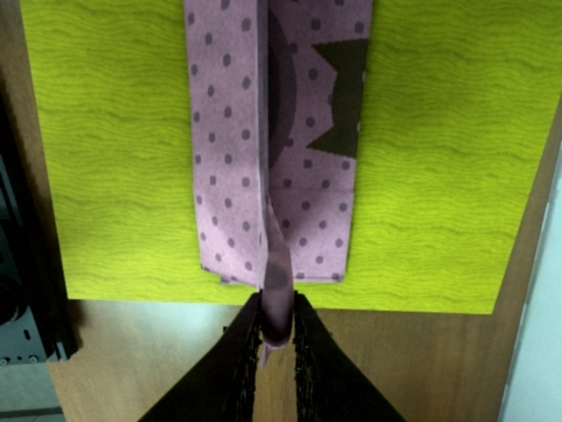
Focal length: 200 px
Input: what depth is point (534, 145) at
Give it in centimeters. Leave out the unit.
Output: 19.6
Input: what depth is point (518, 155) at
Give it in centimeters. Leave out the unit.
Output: 19.7
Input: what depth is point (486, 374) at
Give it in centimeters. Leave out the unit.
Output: 35.7
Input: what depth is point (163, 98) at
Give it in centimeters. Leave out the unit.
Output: 17.7
